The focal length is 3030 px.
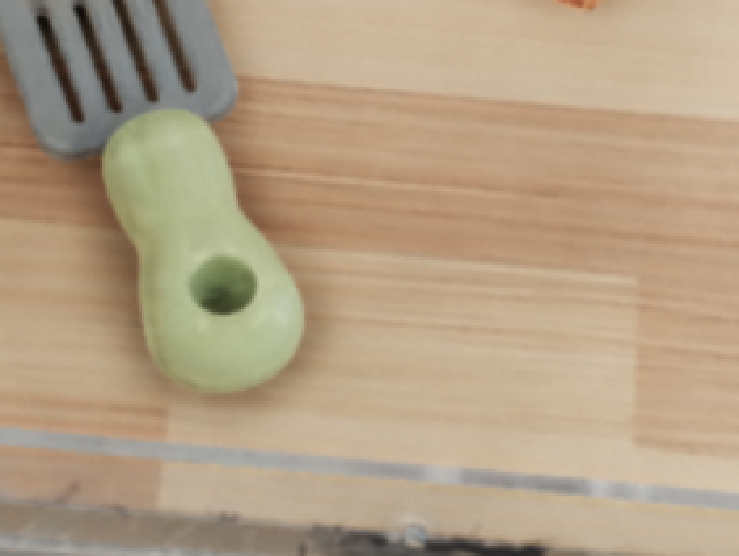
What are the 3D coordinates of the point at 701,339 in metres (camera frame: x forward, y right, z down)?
(0.463, 0.051, 0.009)

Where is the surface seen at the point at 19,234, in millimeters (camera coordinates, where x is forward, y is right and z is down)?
(469, -54, -7)

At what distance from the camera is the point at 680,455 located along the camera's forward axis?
45.3cm

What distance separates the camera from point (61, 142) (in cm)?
47.3

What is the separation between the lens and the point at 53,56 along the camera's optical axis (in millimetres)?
487

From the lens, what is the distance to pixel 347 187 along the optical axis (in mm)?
476

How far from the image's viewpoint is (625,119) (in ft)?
1.59

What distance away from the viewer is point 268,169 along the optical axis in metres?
0.48

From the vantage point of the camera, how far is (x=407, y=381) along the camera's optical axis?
0.46 metres

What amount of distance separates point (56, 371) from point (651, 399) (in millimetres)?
90

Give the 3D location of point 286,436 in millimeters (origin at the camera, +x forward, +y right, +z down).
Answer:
(452, -12, 24)

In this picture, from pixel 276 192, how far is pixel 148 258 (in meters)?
0.03

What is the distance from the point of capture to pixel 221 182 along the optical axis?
460 mm

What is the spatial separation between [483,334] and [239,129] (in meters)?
0.05

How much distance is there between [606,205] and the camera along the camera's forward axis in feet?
1.56

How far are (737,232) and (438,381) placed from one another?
0.06 metres

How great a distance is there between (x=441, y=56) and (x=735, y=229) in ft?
0.18
